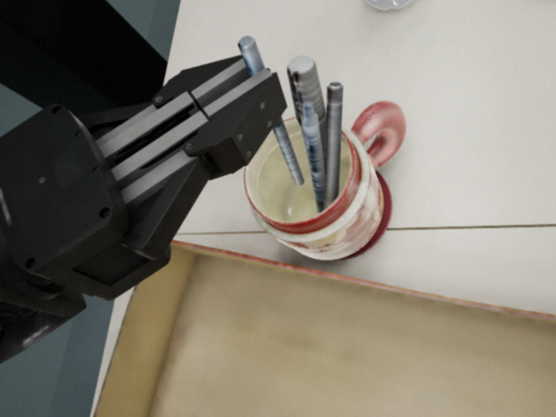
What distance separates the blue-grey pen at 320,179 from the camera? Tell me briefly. It's about 29 cm away.
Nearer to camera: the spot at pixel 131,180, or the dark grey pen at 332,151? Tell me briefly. The closer one is the spot at pixel 131,180.
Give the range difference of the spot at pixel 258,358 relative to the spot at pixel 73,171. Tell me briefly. 16 cm.
